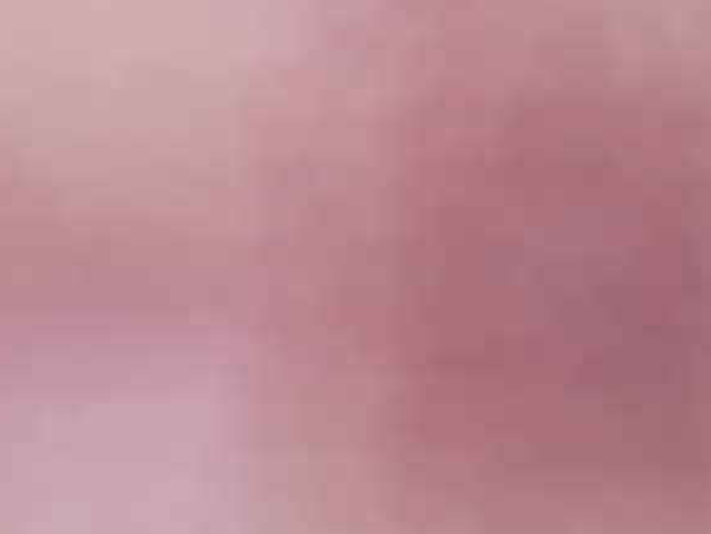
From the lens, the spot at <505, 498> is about 172 millimetres away.
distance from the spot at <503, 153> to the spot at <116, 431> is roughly 58 millimetres
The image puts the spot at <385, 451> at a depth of 173 millimetres.
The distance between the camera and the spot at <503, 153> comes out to 173 millimetres.
